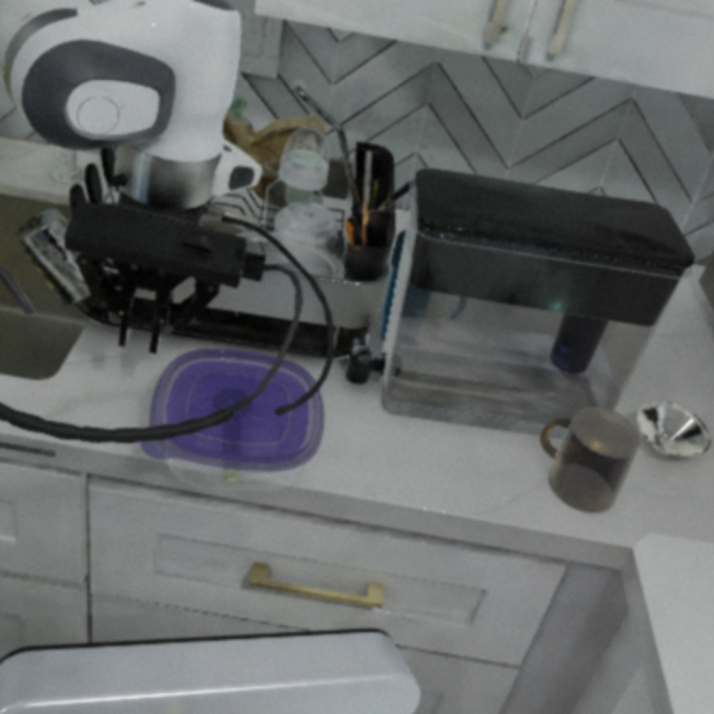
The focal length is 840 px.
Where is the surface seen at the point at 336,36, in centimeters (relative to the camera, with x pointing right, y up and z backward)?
(-3.0, 47.5, -120.7)

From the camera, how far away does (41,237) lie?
0.925 meters

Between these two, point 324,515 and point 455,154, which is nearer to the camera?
point 324,515

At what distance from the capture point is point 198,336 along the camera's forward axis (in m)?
1.006

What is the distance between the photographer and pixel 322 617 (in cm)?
100.7

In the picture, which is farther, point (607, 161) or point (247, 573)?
point (607, 161)

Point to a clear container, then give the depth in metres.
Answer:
[450,351], 0.915 metres

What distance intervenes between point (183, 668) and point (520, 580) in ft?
2.152

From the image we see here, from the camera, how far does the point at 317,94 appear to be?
126.4 centimetres

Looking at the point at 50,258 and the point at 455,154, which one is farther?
the point at 455,154

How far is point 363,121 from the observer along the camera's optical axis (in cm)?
128.5

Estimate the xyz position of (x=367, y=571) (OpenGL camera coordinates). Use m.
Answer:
(0.011, -0.237, -0.958)

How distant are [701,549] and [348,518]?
0.367 m

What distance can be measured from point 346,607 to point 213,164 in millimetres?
549

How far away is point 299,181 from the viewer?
3.406 ft

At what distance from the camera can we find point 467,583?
0.951m

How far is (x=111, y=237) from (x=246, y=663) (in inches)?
15.53

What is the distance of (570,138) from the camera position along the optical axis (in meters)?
1.278
